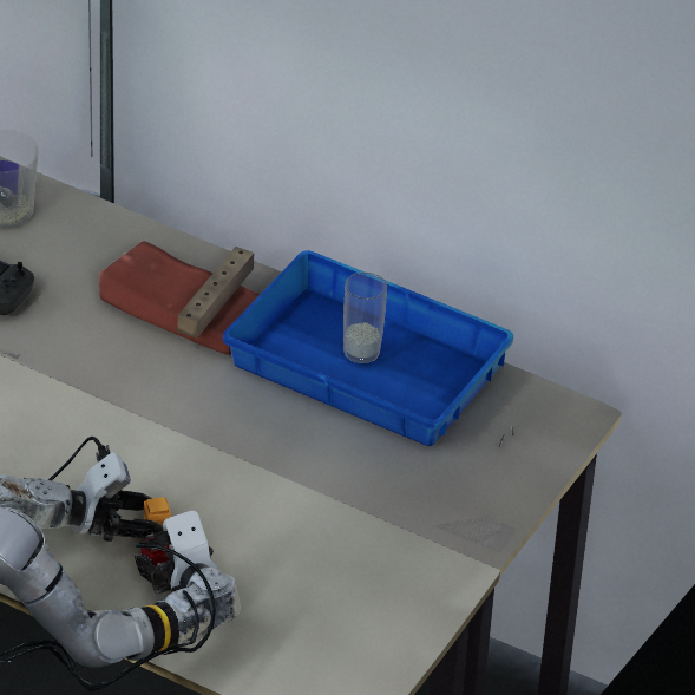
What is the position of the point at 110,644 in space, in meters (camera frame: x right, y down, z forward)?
(-0.298, 0.374, 3.775)

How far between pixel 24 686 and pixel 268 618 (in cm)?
104.6

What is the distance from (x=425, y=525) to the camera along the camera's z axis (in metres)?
4.173

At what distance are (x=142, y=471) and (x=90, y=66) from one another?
0.827 m

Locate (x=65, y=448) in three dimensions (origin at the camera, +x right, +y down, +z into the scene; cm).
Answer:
(-40.0, 14.4, 425.7)

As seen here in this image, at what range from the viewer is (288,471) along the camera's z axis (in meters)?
4.243

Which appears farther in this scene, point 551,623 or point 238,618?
point 551,623

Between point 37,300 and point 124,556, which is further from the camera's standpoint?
point 37,300

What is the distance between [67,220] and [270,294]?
0.394m

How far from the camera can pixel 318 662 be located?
3965mm

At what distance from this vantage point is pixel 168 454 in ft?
13.970

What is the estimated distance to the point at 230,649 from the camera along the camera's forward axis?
3975 mm

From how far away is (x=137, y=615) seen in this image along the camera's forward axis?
3.819 metres

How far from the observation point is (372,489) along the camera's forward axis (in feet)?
13.855

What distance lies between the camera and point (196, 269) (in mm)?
4511

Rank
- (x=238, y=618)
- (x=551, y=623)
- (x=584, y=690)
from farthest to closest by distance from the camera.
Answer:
(x=584, y=690) → (x=551, y=623) → (x=238, y=618)

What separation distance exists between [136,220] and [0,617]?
815mm
